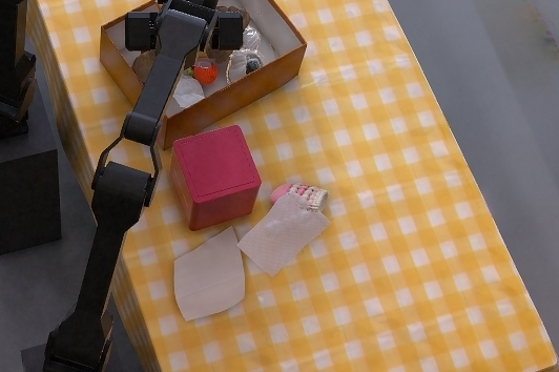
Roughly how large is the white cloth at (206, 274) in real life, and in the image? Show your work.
True size ~ 11.7 cm
Endpoints: (174, 286), (242, 263)
Size in pixels = sqrt((242 - 174)**2 + (286 - 263)**2) = 72 px
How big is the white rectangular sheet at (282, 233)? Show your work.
True size ~ 12.3 cm
Endpoints: (255, 263), (306, 208)
Size in pixels = sqrt((306 - 255)**2 + (263 - 208)**2) = 75 px
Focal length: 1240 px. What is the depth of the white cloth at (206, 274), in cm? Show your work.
Distance from the camera = focal length * true size / size in pixels = 1240 * 11.7 / 72 = 201.5 cm
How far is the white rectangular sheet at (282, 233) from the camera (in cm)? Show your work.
Distance from the camera = focal length * true size / size in pixels = 1240 * 12.3 / 75 = 203.4 cm
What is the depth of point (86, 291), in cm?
174.6
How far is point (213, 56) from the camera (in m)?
2.133
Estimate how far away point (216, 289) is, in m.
1.988
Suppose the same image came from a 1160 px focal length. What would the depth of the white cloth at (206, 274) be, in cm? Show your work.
Distance from the camera = focal length * true size / size in pixels = 1160 * 11.7 / 72 = 188.5 cm
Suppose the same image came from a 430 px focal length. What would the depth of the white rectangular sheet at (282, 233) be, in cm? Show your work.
Distance from the camera = focal length * true size / size in pixels = 430 * 12.3 / 75 = 70.5 cm
